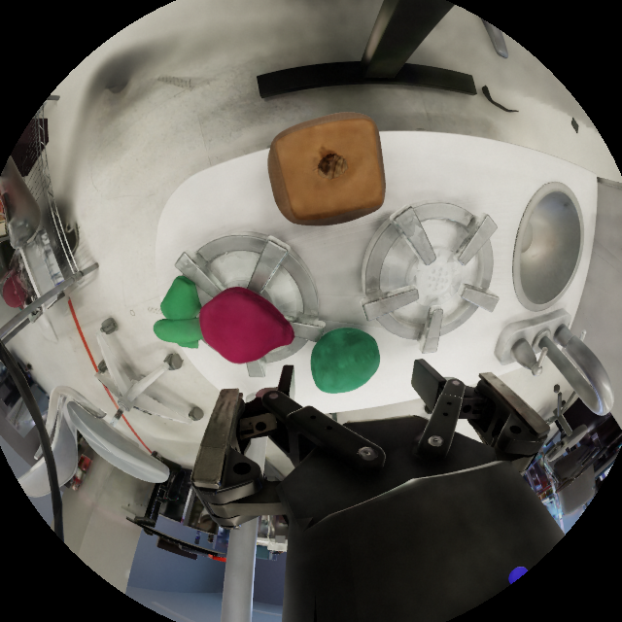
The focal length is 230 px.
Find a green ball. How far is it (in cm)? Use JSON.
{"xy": [331, 372], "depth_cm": 17.1}
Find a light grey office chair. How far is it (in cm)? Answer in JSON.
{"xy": [113, 445], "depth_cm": 46.8}
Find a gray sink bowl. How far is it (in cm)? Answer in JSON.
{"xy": [536, 275], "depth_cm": 21.8}
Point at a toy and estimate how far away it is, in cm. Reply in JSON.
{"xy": [254, 318], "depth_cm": 15.3}
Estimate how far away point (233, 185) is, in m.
0.158
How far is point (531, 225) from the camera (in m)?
0.206
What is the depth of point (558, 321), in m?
0.191
